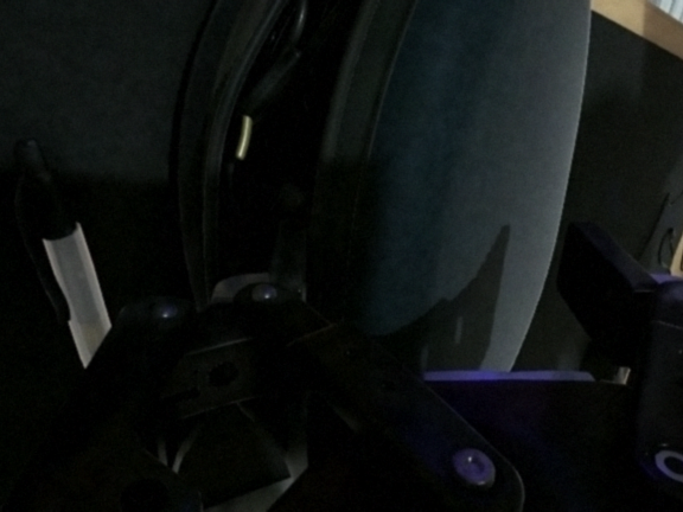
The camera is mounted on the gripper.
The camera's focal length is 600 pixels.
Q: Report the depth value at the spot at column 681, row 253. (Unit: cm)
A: ~72.0 cm
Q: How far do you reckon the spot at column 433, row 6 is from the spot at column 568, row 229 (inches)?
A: ~2.8 in
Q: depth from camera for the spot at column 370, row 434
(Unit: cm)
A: ~8.2 cm
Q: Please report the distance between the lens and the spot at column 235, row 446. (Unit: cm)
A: ~26.6 cm
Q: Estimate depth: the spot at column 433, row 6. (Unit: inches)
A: ~5.1 in
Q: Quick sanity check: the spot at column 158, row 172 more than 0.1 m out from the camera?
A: yep
